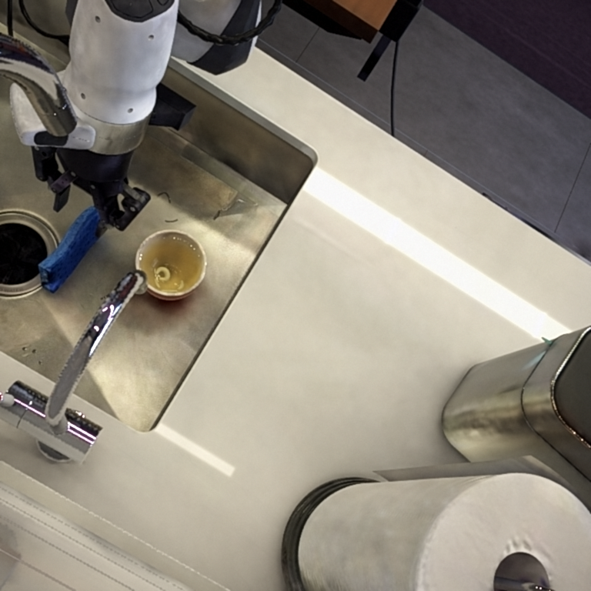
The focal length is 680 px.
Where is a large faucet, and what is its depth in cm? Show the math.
Pixel: (60, 116)
Edges: (23, 92), (53, 67)
Apparent size = √((53 - 23)² + (92 - 67)²) = 39 px
Real size ≈ 2.8 cm
Depth = focal length · real size / apparent size = 680 · 2.8 / 39 = 48.8 cm
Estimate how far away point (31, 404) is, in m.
0.618
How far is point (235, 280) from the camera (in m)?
0.970
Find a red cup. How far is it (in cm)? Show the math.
Pixel: (167, 280)
Edges: (156, 232), (188, 295)
Apparent size = √((188 - 156)² + (295 - 232)²) = 71 px
Real size ≈ 9.4 cm
Depth = focal length · real size / apparent size = 680 · 9.4 / 71 = 90.0 cm
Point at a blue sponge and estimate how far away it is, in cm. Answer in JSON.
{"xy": [55, 262], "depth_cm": 84.9}
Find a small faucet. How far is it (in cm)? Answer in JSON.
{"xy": [61, 439], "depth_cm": 61.8}
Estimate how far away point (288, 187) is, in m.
0.986
